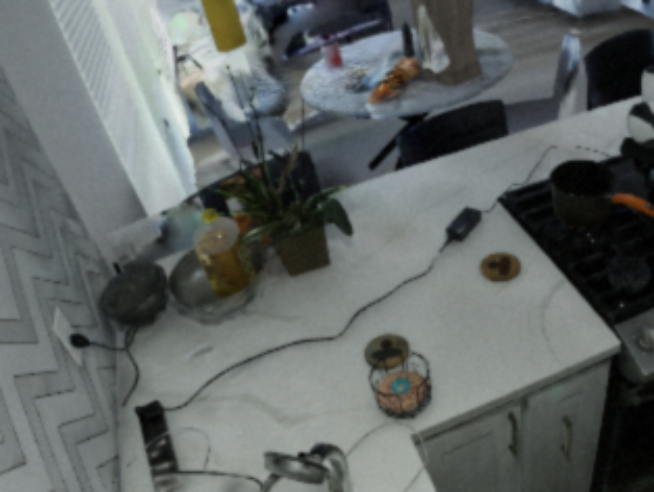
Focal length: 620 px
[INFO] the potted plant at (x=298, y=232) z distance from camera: 1.58 metres.
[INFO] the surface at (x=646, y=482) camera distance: 1.60 metres.
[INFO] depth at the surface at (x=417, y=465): 1.13 metres.
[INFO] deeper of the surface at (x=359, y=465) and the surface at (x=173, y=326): The surface at (x=173, y=326).
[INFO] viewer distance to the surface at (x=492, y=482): 1.44 metres.
